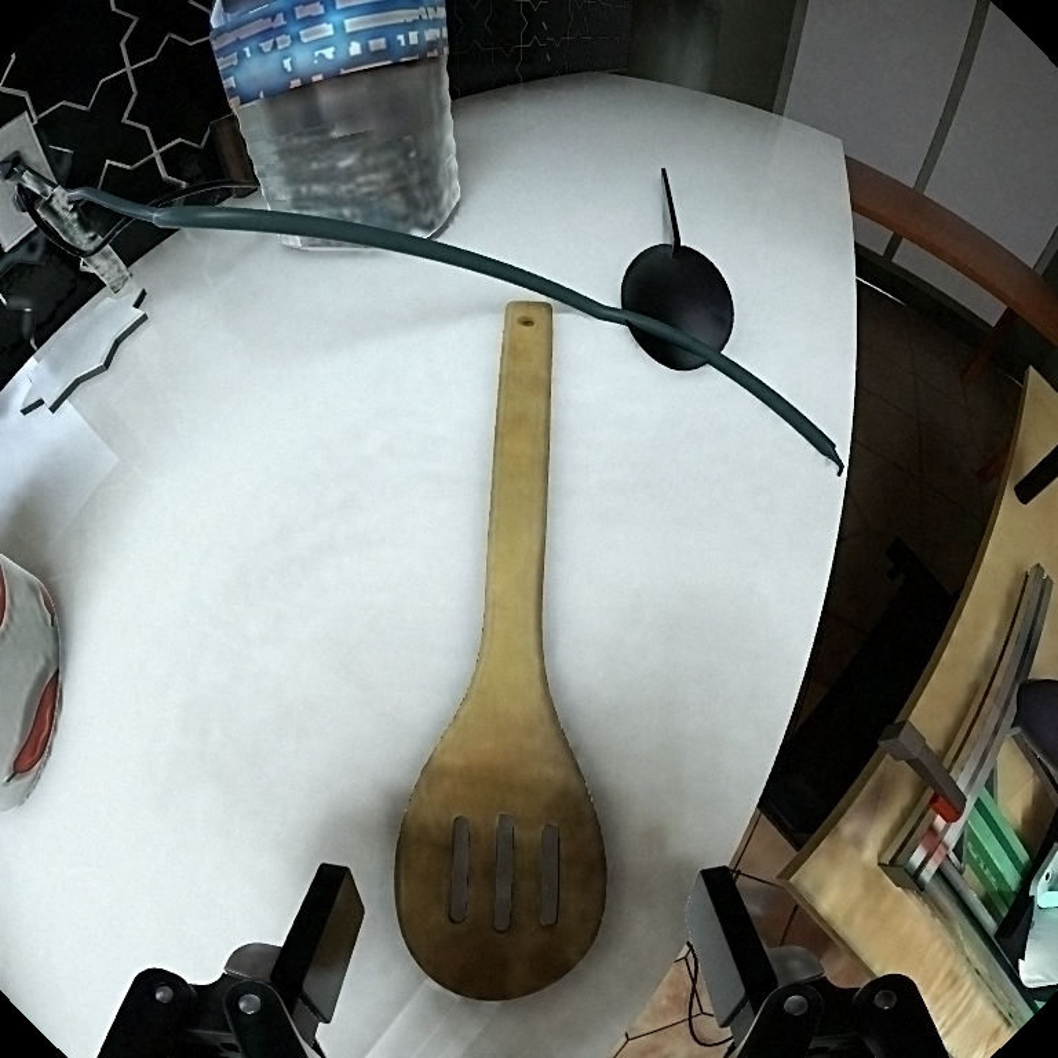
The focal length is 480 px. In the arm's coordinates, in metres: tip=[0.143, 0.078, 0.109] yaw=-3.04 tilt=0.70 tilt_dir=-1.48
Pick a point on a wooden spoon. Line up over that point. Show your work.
Wooden spoon: pixel (499, 758)
Going straight down, the gripper lands at: (524, 856)
Offset right in the image: about -0.007 m
Offset up in the image: about 0.031 m
Image right, in the arm's axes = (cos(yaw), sin(yaw)) = (cos(-3.04), sin(-3.04)) = (-0.995, -0.101)
Image up, in the arm's axes = (-sin(yaw), cos(yaw)) = (0.101, -0.995)
Move = offset right * image right + offset up * image up = -0.007 * (-0.995, -0.101) + 0.031 * (0.101, -0.995) = (0.010, -0.030) m
Target = tip + move = (0.143, 0.078) + (0.010, -0.030) = (0.153, 0.048) m
Distance to move = sqrt(0.010^2 + (-0.030)^2) = 0.032 m
Already lined up (within 0.02 m)? 0.032 >= 0.02, so no
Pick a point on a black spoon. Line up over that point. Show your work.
Black spoon: pixel (661, 291)
Going straight down, the gripper lands at: (524, 856)
Offset right in the image: about 0.080 m
Offset up in the image: about 0.270 m
Image right, in the arm's axes = (cos(yaw), sin(yaw)) = (cos(-3.04), sin(-3.04)) = (-0.995, -0.101)
Image up, in the arm's axes = (-sin(yaw), cos(yaw)) = (0.101, -0.995)
Move = offset right * image right + offset up * image up = 0.080 * (-0.995, -0.101) + 0.270 * (0.101, -0.995) = (-0.052, -0.277) m
Target = tip + move = (0.143, 0.078) + (-0.052, -0.277) = (0.091, -0.199) m
Distance to move = sqrt((-0.052)^2 + (-0.277)^2) = 0.282 m
Already lined up (within 0.02 m)? 0.282 >= 0.02, so no
